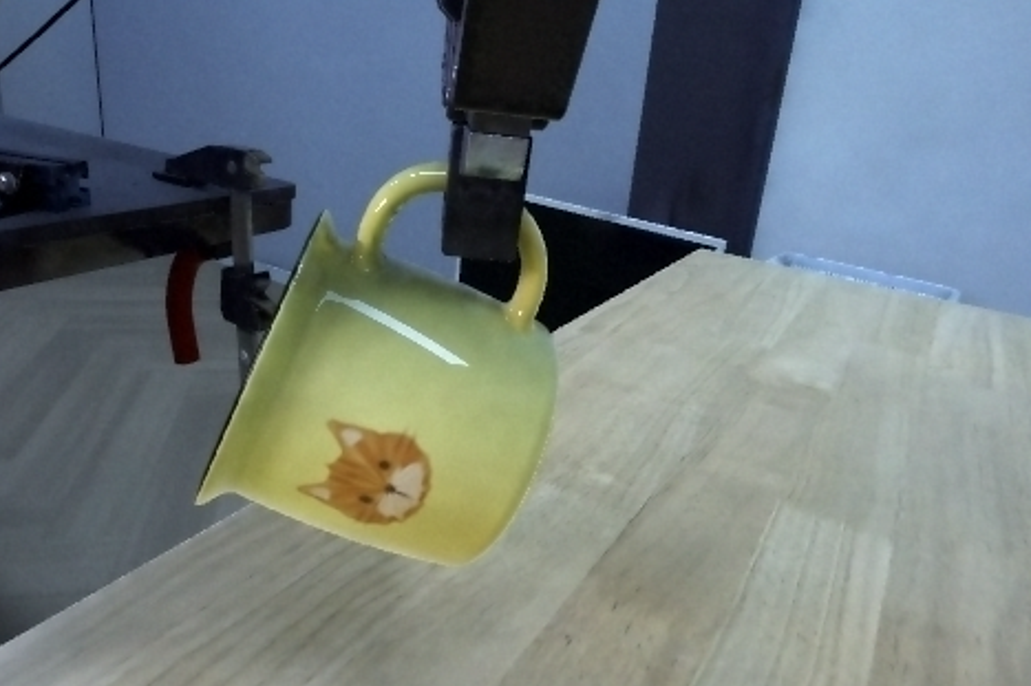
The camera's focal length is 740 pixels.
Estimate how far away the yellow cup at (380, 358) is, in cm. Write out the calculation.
Real size ≈ 8.4 cm
Endpoints: (274, 312), (551, 434)
Size in pixels = √((551 − 274)² + (434 − 312)²) = 303 px
Distance from the camera = focal length × real size ÷ size in pixels = 740 × 8.4 ÷ 303 = 20.5 cm
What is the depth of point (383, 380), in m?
0.196
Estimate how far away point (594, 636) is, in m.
0.264
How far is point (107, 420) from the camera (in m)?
1.712
